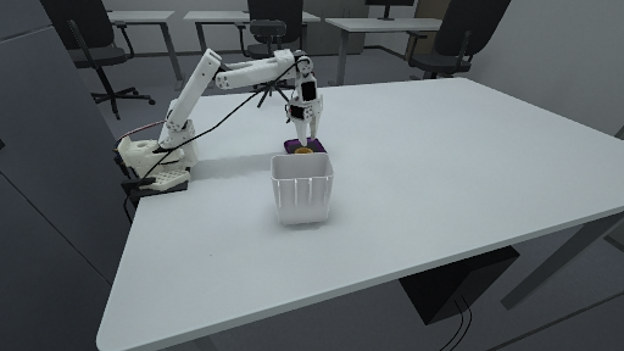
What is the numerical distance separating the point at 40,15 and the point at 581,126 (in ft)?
5.154

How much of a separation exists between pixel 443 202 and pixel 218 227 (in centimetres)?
40.6

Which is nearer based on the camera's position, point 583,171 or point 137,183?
point 137,183

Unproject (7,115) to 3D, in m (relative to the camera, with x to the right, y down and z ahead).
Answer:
(-0.642, -0.127, 0.513)

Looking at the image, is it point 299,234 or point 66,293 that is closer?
point 299,234

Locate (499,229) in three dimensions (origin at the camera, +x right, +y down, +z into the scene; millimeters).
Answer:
(317, 92, 411)

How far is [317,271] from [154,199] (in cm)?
32.6

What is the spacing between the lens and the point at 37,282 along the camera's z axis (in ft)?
1.698

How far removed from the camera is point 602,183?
1.702ft

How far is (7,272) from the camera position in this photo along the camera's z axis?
1.516 feet

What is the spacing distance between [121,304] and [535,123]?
3.493 feet

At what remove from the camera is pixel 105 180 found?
81.7 centimetres

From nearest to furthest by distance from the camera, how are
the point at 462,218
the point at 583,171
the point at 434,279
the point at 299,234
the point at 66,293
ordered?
1. the point at 299,234
2. the point at 462,218
3. the point at 583,171
4. the point at 66,293
5. the point at 434,279

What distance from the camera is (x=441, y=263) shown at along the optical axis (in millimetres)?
378

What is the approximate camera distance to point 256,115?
730mm

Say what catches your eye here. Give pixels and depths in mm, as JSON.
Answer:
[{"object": "white container", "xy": [307, 173], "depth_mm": 415}]

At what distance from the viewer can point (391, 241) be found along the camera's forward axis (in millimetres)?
386

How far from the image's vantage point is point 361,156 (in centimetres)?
57.2
